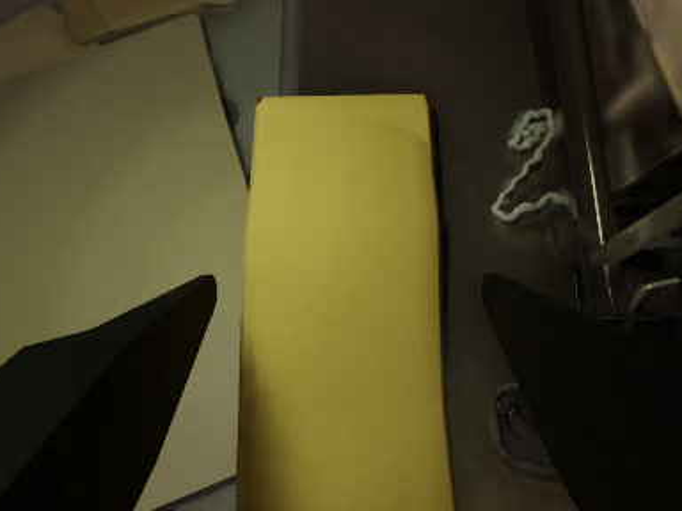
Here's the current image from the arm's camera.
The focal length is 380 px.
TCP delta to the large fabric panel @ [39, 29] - 18.0 cm left, 6.9 cm up, 18.6 cm forward.
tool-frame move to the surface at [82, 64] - 14.8 cm left, 5.0 cm up, 16.5 cm forward.
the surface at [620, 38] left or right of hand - Right.
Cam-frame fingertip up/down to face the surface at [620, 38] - Up.
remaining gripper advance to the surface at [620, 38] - 1.5 cm.
